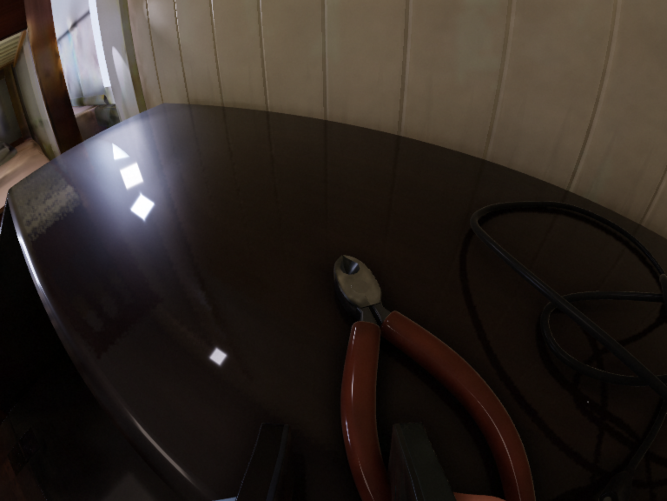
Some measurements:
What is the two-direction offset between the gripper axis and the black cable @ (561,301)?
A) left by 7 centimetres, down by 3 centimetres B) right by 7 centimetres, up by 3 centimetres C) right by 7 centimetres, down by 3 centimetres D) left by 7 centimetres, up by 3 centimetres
B) right by 7 centimetres, up by 3 centimetres

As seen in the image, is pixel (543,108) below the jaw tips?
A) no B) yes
A) no

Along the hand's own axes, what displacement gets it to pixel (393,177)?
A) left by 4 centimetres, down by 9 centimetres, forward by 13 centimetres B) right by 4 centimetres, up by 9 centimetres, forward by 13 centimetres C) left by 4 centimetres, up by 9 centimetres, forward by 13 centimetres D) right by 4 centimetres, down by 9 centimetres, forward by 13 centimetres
B) right by 4 centimetres, up by 9 centimetres, forward by 13 centimetres

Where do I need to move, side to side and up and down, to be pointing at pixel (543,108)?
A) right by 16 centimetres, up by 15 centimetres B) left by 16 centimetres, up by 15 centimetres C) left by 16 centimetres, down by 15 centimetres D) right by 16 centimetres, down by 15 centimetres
A) right by 16 centimetres, up by 15 centimetres

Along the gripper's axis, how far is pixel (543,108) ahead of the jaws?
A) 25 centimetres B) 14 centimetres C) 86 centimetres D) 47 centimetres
B) 14 centimetres

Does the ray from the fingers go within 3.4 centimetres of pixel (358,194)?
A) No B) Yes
A) No

